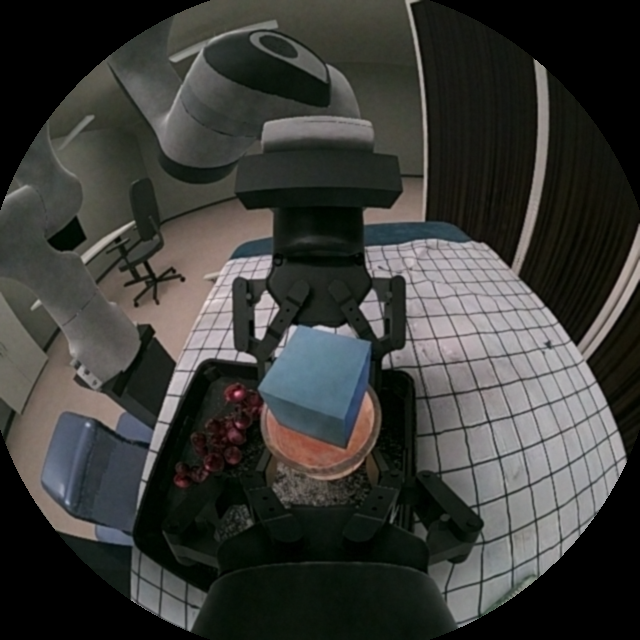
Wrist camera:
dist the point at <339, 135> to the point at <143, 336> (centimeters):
49
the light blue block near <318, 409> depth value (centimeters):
11
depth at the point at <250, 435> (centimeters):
25
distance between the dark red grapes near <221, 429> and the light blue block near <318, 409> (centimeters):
18
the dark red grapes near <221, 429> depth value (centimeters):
22
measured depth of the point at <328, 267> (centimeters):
17
